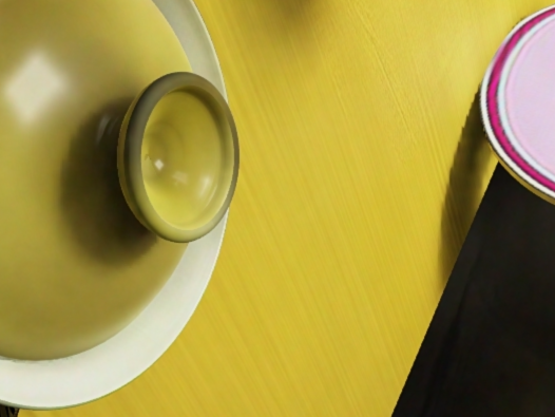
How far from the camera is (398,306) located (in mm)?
437

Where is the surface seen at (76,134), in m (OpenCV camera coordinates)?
(-0.033, -0.012, 0.151)

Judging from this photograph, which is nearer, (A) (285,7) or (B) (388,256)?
(A) (285,7)

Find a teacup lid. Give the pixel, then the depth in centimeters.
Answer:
[11,140], 14.4 centimeters

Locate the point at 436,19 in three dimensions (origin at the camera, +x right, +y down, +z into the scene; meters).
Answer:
(0.086, -0.102, 0.469)

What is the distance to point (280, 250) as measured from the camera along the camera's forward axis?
0.340 metres

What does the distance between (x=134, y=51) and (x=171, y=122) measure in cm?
1.6

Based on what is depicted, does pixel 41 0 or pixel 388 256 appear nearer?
pixel 41 0

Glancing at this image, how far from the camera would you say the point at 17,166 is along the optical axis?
14.4cm

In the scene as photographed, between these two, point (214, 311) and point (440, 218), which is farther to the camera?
point (440, 218)

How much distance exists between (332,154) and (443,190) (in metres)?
0.133

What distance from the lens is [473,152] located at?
1.730ft

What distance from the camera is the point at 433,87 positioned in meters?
0.468

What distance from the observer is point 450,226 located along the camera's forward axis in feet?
1.630

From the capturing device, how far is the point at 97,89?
0.154 meters

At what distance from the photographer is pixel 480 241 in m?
0.609

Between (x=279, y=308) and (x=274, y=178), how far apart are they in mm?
50

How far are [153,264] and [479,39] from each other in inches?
15.91
